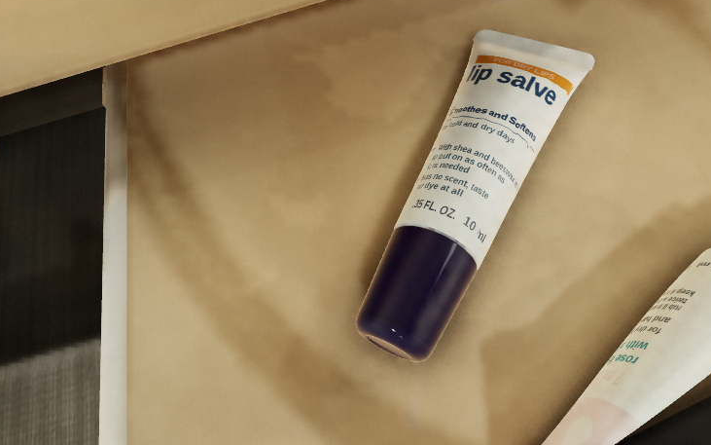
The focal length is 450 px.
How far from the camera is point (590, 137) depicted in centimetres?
10.5

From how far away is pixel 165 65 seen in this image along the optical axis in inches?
5.41

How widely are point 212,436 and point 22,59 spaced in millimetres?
72

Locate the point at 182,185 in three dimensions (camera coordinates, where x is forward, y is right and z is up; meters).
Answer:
(0.119, -0.044, 0.009)

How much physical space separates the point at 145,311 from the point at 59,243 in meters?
1.034

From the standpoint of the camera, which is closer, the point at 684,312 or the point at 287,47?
the point at 684,312

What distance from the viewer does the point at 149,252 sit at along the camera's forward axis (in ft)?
0.367

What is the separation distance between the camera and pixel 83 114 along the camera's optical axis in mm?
1113

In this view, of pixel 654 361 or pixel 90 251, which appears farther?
pixel 90 251

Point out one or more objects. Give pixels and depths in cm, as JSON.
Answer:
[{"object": "small white tube", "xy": [650, 370], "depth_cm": 6.6}]

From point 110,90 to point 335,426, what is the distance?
0.119m

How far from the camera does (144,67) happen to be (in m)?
0.139

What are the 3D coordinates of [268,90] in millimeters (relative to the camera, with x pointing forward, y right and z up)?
(127, -23, 36)

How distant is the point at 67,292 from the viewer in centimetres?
92.0

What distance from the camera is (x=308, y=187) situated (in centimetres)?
11.2

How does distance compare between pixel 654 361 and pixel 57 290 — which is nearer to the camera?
pixel 654 361

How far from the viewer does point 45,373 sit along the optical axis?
0.856 m

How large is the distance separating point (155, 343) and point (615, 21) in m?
0.140
